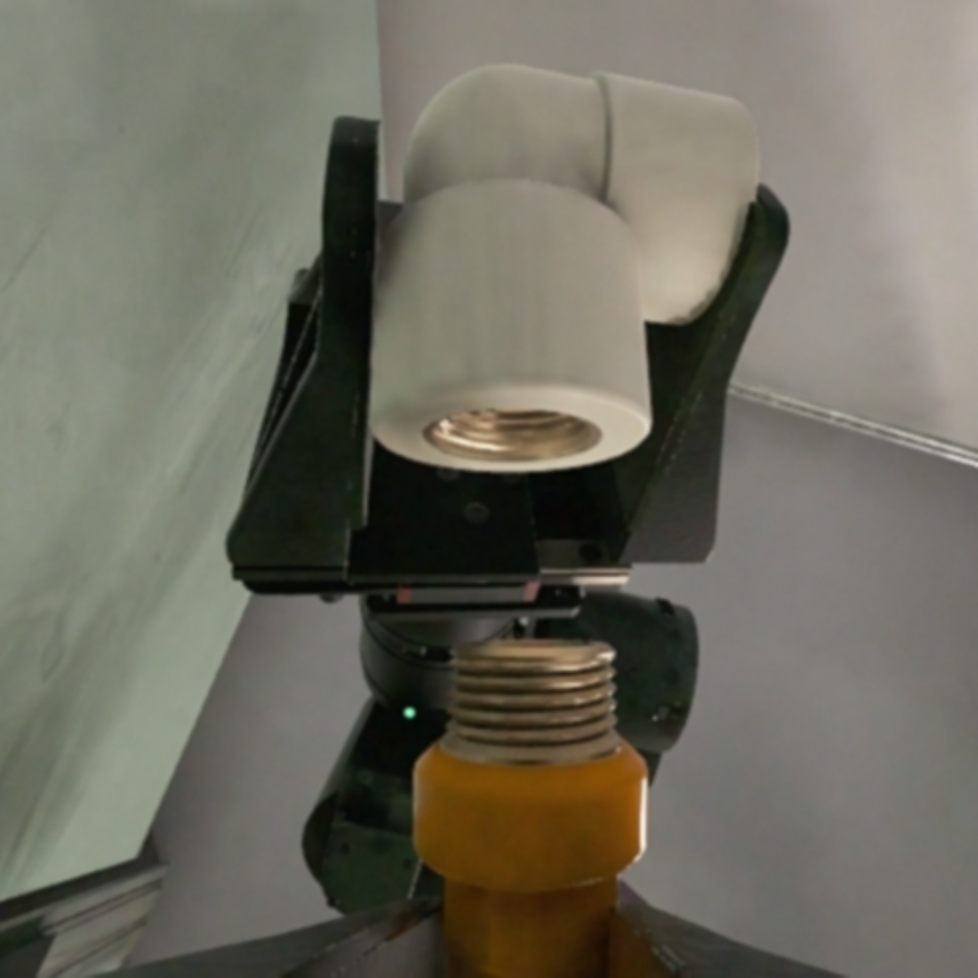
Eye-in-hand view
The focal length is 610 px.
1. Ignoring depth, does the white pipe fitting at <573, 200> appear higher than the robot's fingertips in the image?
Yes.
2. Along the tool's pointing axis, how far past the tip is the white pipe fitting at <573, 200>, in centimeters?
~1.3 cm.
